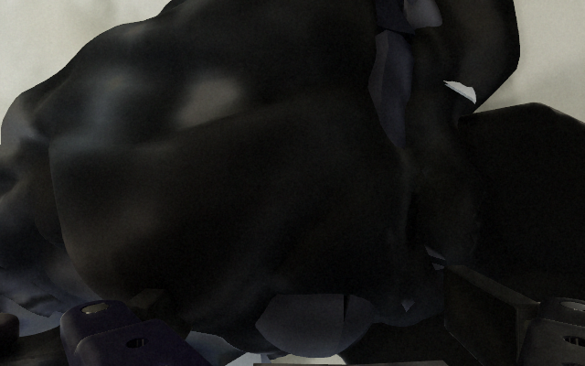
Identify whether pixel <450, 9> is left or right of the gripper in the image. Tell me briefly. It's right for pixel <450, 9>.
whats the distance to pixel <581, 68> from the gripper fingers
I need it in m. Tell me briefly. I'd put it at 0.222 metres.
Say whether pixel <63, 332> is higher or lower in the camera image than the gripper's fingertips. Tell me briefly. Pixel <63, 332> is lower in the camera image.
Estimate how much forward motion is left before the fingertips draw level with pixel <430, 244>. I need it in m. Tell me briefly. Approximately 0.006 metres.
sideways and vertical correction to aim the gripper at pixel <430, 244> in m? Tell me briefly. About 0.047 metres to the right and 0.015 metres up.
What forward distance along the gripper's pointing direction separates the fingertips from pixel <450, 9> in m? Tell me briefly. I'd say 0.020 metres.
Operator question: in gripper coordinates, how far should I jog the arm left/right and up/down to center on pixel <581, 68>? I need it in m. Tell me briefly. Move 0.174 metres to the right and 0.113 metres up.
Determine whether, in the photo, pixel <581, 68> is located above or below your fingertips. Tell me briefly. Pixel <581, 68> appears above the fingertips in the photo.
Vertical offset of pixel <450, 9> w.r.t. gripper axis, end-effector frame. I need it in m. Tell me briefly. Go 0.118 metres up.
